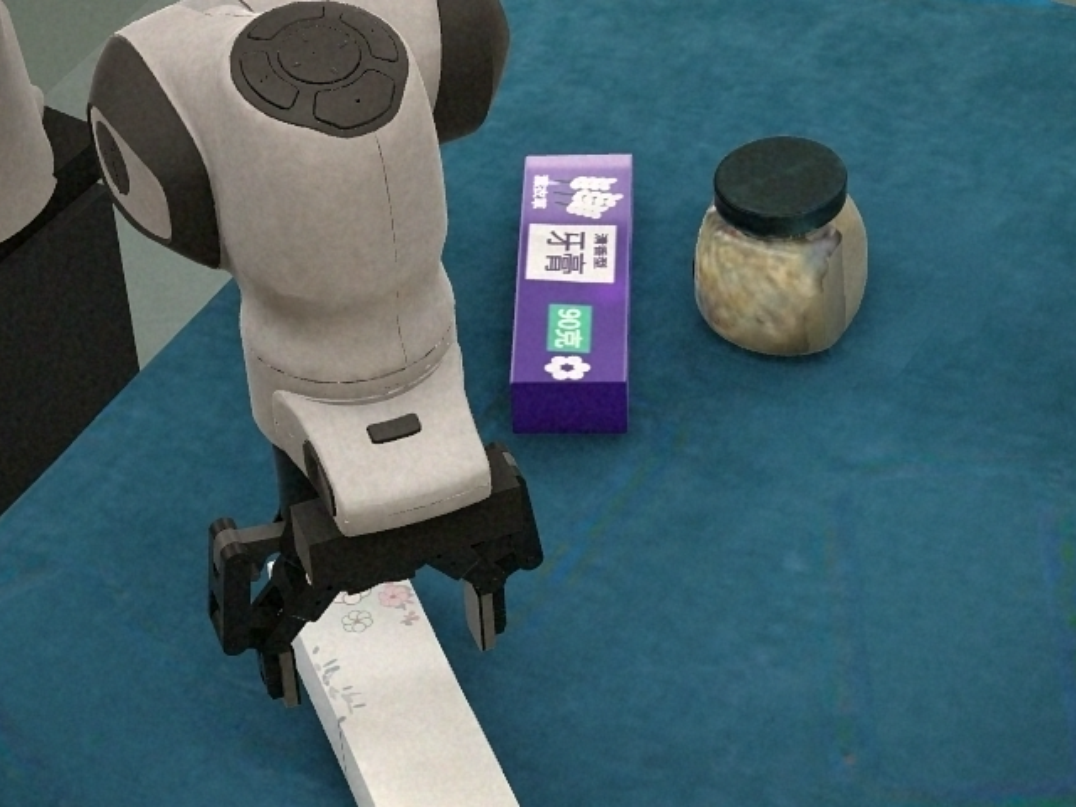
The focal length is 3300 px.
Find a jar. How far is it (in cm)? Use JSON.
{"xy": [811, 301], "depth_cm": 167.4}
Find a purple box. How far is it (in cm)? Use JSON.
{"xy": [569, 232], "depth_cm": 173.9}
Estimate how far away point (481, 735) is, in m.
1.474
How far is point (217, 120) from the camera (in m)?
1.276
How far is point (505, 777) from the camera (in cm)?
145.4
